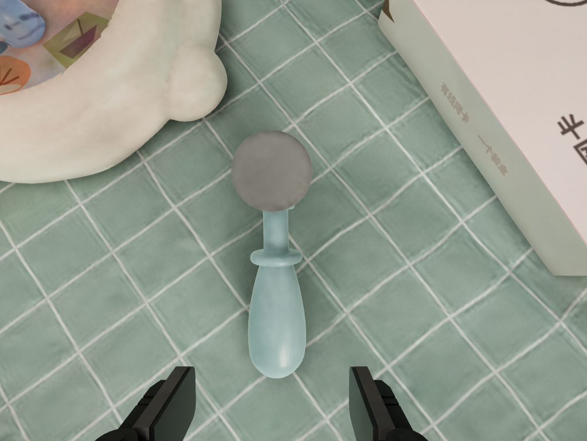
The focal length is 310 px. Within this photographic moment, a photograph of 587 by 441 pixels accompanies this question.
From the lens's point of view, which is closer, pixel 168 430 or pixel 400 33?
pixel 168 430

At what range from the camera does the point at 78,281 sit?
0.194 m

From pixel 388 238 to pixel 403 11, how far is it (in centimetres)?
14.0

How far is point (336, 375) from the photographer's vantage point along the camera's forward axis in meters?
0.184

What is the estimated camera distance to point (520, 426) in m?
0.179

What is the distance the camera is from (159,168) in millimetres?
206

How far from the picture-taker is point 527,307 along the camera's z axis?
186 mm

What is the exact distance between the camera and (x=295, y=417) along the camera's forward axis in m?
0.181

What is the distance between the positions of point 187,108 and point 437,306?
196 millimetres

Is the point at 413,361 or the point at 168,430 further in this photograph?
the point at 413,361

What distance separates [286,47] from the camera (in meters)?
0.217

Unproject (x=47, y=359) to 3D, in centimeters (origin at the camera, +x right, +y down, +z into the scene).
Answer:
(-14.6, 8.3, 18.6)

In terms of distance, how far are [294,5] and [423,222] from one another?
0.176 meters

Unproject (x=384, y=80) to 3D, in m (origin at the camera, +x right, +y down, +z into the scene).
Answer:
(0.061, -0.094, 0.212)

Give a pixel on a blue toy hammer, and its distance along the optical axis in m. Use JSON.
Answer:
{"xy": [275, 166], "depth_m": 0.128}

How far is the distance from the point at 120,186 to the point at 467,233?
0.225 m

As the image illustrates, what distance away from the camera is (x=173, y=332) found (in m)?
0.189
